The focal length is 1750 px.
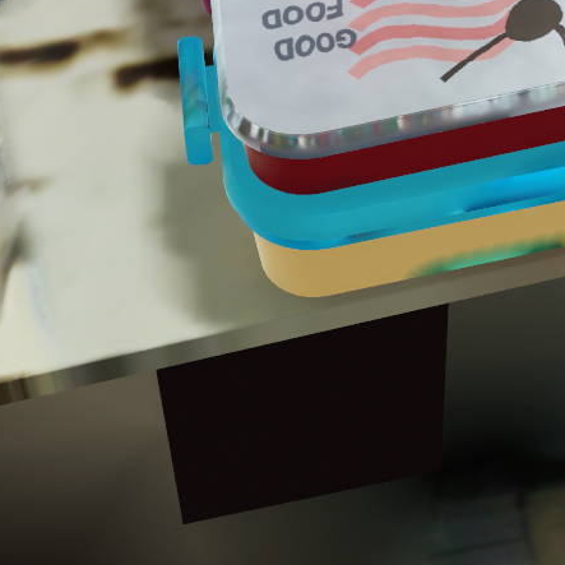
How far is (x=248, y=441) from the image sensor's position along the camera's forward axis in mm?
1578

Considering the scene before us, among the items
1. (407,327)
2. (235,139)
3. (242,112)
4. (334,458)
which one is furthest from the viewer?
(334,458)

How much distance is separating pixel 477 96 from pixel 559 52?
0.044 metres

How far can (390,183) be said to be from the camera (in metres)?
0.778

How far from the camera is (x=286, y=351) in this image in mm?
1484

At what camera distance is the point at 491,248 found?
82.8cm

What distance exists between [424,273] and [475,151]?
84 mm

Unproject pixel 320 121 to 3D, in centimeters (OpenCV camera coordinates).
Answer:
(1.6, -6.8, 73.6)

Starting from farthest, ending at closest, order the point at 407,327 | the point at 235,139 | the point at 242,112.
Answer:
the point at 407,327, the point at 235,139, the point at 242,112

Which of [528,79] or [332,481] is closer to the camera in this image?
[528,79]

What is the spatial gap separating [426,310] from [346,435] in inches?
7.12

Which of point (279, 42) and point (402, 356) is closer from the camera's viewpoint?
point (279, 42)

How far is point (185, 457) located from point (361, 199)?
83.5cm

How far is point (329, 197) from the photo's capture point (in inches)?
30.48

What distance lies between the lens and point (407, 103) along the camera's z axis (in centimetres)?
74.0

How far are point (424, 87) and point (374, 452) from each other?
0.924 m

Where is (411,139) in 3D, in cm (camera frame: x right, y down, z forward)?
(5.5, -6.2, 75.2)

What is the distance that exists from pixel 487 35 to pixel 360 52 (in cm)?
5.7

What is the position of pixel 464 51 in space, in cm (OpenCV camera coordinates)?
(7.9, -10.0, 75.7)

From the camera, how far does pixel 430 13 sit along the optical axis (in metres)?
0.773

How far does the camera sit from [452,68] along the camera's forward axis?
0.751 m

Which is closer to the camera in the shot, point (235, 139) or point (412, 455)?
point (235, 139)

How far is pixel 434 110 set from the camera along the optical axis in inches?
29.01
